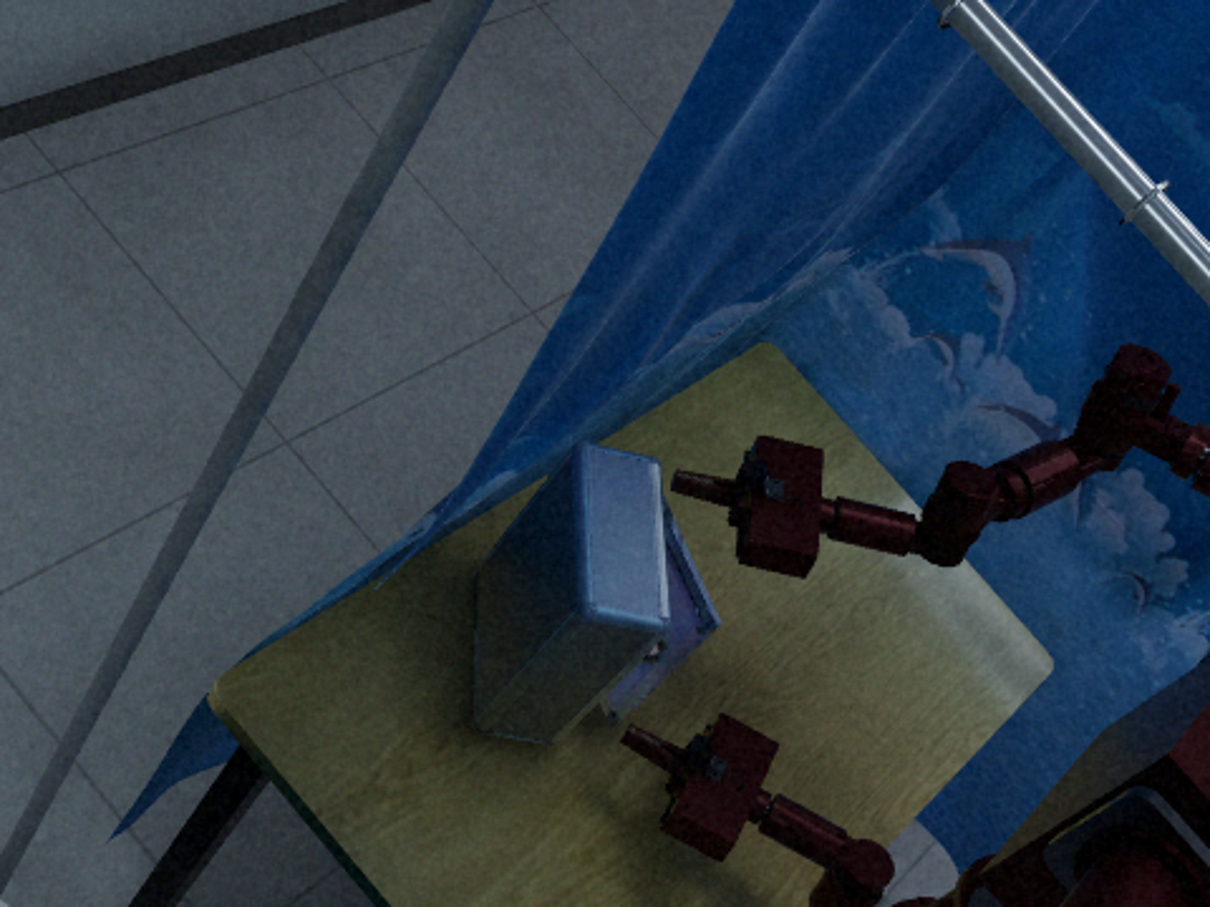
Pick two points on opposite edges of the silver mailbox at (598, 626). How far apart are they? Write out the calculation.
Actual size ≈ 24.2 cm
Opposite edges: (504, 531), (657, 685)
Apparent size = √((657 − 504)² + (685 − 531)²) = 217 px
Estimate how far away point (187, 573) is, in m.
2.72
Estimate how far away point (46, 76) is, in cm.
293.5
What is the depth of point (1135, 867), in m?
1.59
